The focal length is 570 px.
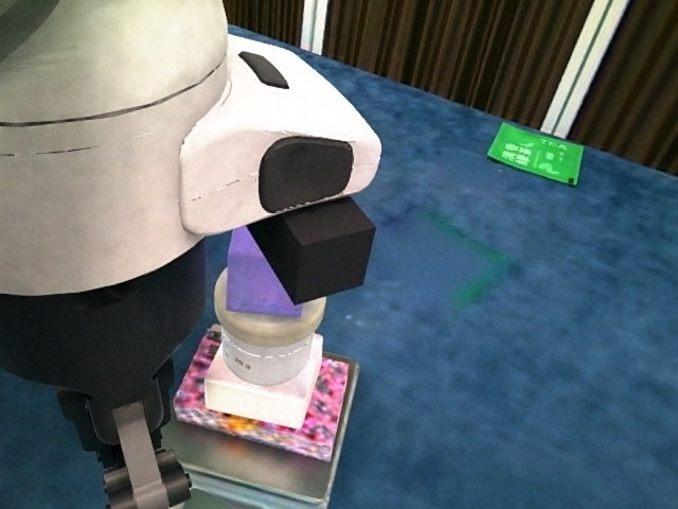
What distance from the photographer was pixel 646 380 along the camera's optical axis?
42.4 centimetres

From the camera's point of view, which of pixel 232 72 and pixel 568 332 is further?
pixel 568 332

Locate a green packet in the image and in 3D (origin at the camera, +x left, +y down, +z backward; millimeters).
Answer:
(510,141), at (-199, -131, -660)

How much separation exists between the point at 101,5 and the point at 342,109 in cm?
8.3

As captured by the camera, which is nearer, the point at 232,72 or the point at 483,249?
the point at 232,72

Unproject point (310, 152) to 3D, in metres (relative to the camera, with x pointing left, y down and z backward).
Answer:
(0.008, -0.028, -0.157)

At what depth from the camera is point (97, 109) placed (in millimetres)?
110

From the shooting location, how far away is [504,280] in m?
0.486

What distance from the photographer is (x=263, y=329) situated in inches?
10.28

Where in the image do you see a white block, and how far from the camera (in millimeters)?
(291, 403), 295 millimeters

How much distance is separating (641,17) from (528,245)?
499 millimetres

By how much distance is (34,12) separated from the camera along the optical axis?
0.074 m

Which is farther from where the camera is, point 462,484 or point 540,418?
point 540,418

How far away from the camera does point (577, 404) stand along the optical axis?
1.308 feet

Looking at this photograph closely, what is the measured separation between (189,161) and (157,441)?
0.518ft

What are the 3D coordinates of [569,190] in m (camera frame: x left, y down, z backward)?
(-0.246, -0.069, -0.608)

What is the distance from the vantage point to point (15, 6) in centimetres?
6.7

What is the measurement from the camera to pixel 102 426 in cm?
17.9

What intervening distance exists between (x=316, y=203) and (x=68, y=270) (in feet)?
0.236
